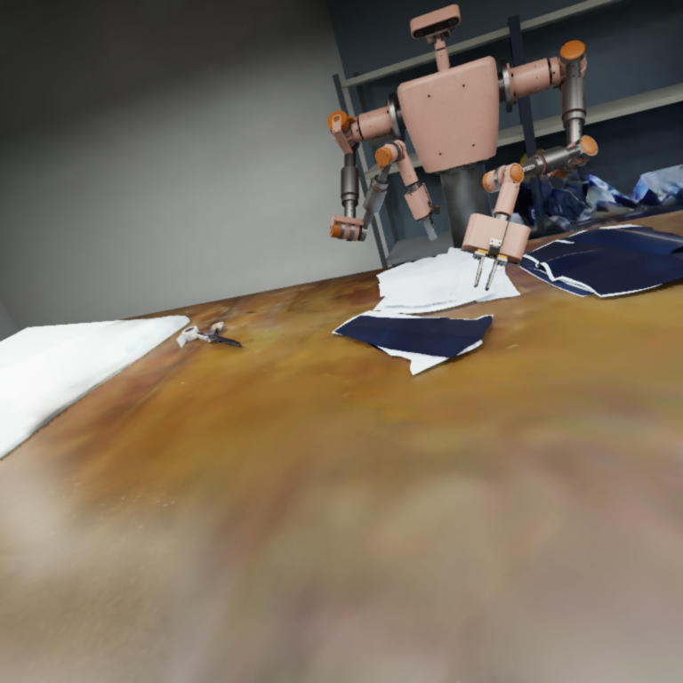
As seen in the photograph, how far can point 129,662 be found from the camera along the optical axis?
68.0 cm

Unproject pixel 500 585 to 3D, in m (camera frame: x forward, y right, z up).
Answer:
(0.631, 0.195, -0.300)

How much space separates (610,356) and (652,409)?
0.188m

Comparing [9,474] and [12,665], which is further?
[9,474]

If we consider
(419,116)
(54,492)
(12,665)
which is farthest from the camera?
(419,116)

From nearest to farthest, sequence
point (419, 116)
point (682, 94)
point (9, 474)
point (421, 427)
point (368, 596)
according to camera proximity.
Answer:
point (368, 596)
point (421, 427)
point (9, 474)
point (419, 116)
point (682, 94)

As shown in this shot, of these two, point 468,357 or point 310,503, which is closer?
point 310,503

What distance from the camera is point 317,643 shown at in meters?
0.629

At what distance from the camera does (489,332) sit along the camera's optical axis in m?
1.234

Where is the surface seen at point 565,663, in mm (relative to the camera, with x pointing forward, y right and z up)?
(532, 232, -334)

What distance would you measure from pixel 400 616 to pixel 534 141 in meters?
2.504

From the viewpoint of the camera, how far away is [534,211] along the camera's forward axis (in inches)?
106.79

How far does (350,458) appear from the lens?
941 mm

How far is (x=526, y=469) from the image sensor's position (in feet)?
2.610

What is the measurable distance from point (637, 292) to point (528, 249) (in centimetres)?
50.7

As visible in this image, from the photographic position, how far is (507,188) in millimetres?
1253

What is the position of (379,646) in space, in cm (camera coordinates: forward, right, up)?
(60.3, 4.4, -35.9)

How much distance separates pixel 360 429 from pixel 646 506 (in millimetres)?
499

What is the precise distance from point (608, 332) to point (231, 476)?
832 millimetres

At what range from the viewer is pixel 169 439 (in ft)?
3.915

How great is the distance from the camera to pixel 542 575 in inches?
24.69

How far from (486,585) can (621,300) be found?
834mm
